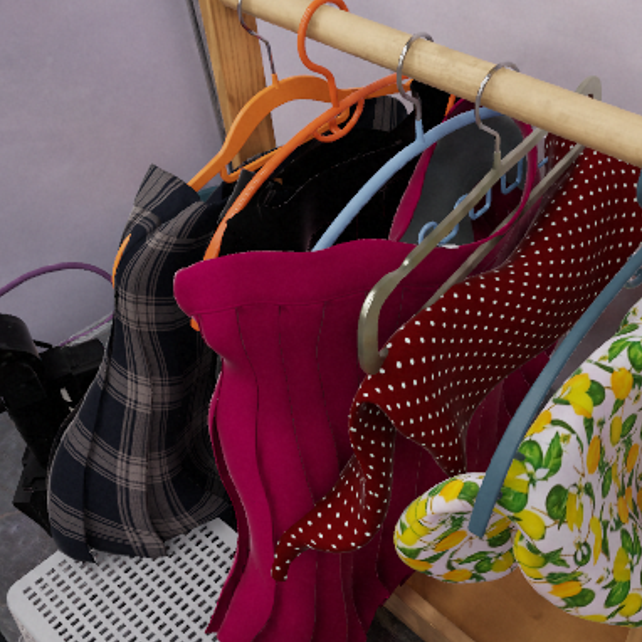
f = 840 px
The camera sees the blue grey hanger at (528, 412) at a depth of 0.498m.
The depth of the orange hanger at (246, 116) is 0.778m.
From where the picture was taken, the spot at pixel (241, 639) is about 0.721m away.
Of the light blue hanger at (394, 165) and the spot at pixel (620, 600), the lower depth value goes to the spot at pixel (620, 600).
The range from the camera to the spot at pixel (173, 353) is 0.812m.
